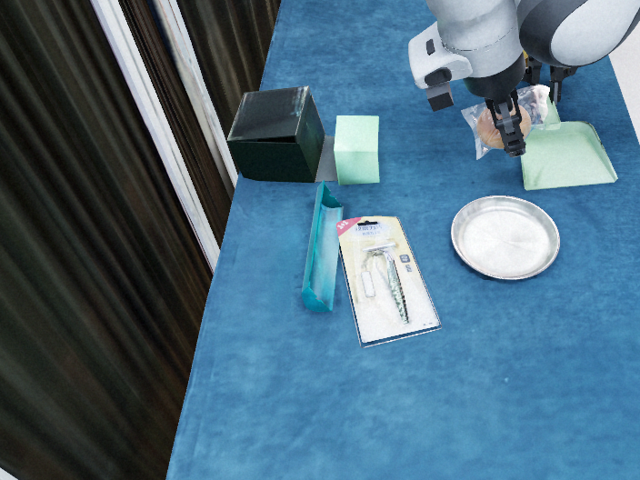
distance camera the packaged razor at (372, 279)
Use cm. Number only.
74.4
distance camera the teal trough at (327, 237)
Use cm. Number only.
81.0
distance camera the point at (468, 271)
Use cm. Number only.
75.3
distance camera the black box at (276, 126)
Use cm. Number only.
83.0
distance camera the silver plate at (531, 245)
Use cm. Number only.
76.4
